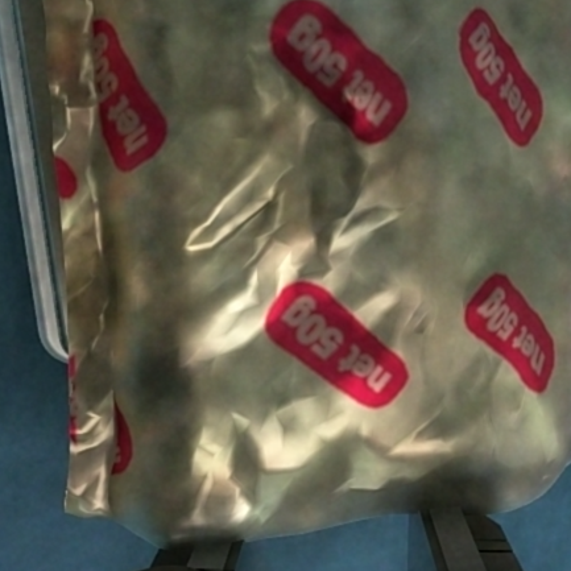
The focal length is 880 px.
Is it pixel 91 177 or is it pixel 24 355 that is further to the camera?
pixel 24 355

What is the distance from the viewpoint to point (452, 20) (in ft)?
0.404

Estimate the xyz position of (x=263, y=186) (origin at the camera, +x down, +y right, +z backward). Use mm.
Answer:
(-13, -3, -120)

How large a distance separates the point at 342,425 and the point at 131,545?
89 mm

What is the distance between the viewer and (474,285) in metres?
0.128

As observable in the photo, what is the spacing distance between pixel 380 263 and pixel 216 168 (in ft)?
0.085

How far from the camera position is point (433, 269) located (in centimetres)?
12.4

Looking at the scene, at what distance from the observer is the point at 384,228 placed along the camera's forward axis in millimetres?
121

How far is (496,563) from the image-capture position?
0.128 metres

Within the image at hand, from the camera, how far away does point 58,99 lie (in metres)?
0.125

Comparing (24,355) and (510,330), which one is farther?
(24,355)

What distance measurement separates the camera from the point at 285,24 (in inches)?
4.60

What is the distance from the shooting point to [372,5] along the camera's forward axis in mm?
117

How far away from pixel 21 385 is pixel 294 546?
0.238 ft

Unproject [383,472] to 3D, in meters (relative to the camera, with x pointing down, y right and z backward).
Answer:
(0.027, 0.014, -0.128)

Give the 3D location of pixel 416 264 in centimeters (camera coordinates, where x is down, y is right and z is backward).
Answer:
(-0.3, 1.8, -12.2)

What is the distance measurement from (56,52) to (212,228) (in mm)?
33

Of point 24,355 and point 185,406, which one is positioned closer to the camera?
point 185,406

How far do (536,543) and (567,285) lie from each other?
0.108 metres

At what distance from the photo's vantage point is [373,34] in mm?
117

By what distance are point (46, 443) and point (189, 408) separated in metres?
0.074
